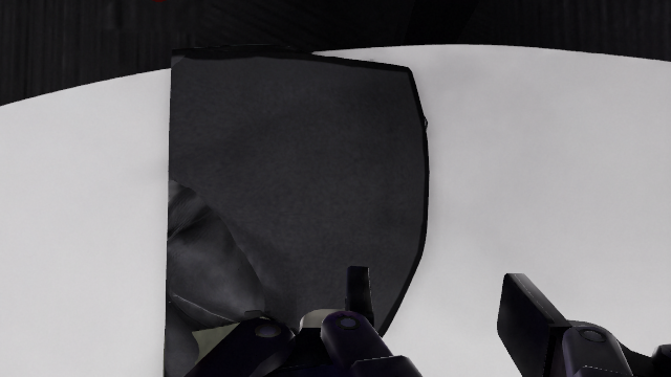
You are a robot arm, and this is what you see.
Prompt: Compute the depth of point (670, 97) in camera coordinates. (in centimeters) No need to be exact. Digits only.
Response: 29

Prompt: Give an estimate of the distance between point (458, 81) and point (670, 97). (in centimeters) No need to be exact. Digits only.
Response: 12

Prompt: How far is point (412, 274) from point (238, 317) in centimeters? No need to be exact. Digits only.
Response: 10

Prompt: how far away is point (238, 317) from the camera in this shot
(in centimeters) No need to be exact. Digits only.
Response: 28

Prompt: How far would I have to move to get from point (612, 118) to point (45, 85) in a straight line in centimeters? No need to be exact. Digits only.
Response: 110

